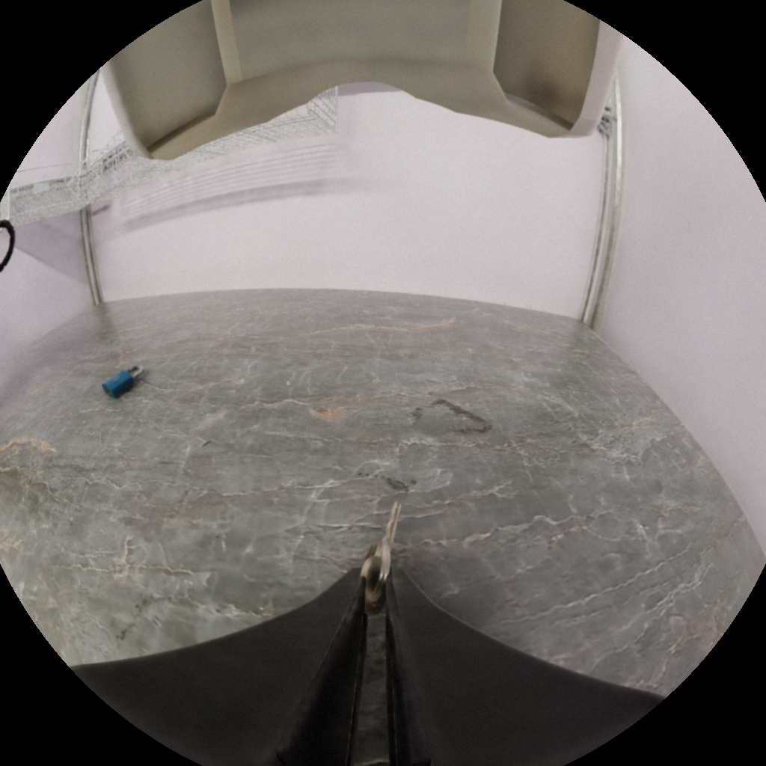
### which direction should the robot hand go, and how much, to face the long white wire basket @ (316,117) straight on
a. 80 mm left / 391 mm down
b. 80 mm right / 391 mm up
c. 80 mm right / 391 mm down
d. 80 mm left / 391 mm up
d. 80 mm left / 391 mm up

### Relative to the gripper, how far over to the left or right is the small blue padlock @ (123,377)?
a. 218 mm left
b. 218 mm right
a. 218 mm left

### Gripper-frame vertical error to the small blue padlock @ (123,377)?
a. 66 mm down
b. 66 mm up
b. 66 mm up

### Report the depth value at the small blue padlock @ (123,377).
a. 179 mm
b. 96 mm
a. 179 mm

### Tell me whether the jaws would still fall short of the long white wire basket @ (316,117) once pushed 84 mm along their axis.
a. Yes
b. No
a. Yes

